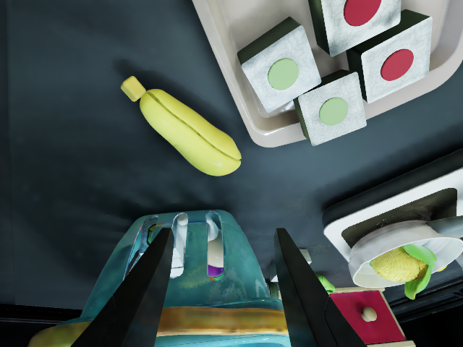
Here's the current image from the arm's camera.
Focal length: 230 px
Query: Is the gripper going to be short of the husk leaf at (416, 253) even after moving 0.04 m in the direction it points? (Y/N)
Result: Y
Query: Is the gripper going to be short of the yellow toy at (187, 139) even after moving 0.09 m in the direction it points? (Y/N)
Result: N
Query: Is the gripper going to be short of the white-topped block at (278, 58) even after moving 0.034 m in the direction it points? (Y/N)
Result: Y
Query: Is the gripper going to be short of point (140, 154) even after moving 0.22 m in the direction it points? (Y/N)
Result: N
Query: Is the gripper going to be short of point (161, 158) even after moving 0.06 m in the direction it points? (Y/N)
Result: Y
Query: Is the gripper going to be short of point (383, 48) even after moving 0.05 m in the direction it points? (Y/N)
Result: Y
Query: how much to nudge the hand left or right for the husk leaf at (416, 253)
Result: right: 0.200 m
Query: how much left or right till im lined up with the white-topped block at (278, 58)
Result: right: 0.030 m
